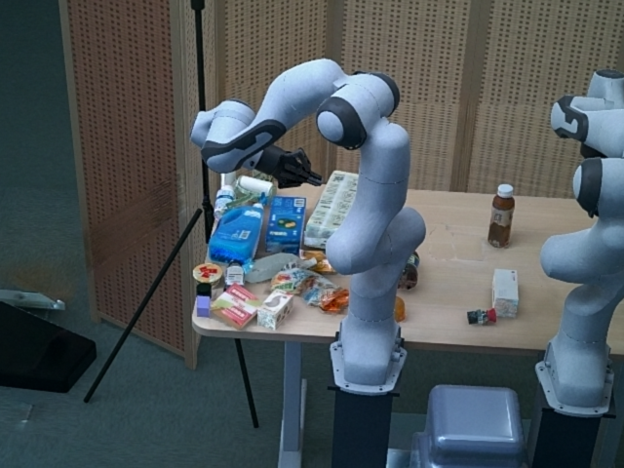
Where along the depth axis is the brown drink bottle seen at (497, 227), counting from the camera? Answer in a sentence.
In this image, the depth of the brown drink bottle seen at (497, 227) is roughly 3.17 m.

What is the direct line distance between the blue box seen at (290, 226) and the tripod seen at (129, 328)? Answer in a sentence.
The tripod seen at (129, 328) lies at a distance from the blue box seen at (290, 226) of about 0.74 m.

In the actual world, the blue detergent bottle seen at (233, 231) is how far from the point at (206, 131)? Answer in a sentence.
Measured point to point, the blue detergent bottle seen at (233, 231) and the point at (206, 131) are 0.42 m apart.

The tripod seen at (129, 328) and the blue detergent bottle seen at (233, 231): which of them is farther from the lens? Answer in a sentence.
Between the tripod seen at (129, 328) and the blue detergent bottle seen at (233, 231), the object deeper in the scene is the tripod.

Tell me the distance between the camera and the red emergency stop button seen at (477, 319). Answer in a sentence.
From the viewpoint of this photo, the red emergency stop button seen at (477, 319) is 2.92 m away.

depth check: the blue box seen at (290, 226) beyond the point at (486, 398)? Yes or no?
yes

